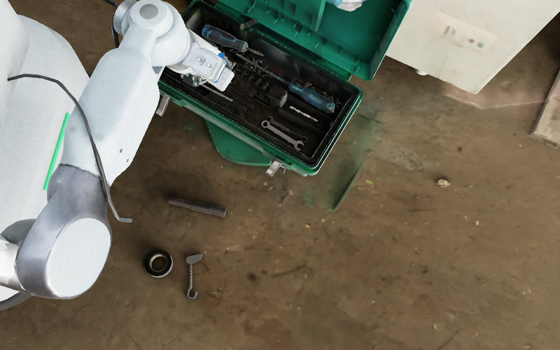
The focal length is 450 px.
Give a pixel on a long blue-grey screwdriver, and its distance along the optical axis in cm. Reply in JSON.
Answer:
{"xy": [311, 96], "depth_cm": 99.2}

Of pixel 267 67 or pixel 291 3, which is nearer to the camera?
pixel 291 3

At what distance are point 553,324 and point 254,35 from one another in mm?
898

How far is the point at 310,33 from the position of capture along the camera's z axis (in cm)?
101.7

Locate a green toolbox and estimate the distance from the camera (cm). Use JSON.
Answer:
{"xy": [283, 25], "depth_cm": 102.2}

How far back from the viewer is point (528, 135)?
1.122m

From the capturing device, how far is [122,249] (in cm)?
99.3

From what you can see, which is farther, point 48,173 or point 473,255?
point 473,255

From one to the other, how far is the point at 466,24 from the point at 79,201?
2.615ft

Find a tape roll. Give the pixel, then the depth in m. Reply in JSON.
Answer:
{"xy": [159, 273], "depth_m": 0.961}

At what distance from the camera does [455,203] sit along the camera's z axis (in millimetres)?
1050

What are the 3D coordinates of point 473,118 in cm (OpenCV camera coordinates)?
(49.6, -14.4, 114.4)

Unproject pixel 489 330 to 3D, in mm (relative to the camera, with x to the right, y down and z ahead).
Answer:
(438, 325, 933)

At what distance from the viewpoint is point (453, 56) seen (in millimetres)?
994

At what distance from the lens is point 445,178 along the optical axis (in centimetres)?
107.8

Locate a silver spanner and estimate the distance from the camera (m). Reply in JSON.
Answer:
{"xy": [280, 133], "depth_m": 0.997}

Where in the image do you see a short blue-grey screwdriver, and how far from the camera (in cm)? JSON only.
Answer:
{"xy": [223, 39], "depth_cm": 102.5}

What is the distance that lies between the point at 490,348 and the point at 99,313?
2.684 ft

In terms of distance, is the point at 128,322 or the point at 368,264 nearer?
the point at 128,322

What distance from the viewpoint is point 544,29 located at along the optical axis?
49.99 inches

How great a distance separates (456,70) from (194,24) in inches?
24.52

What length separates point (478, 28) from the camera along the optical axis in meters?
0.901
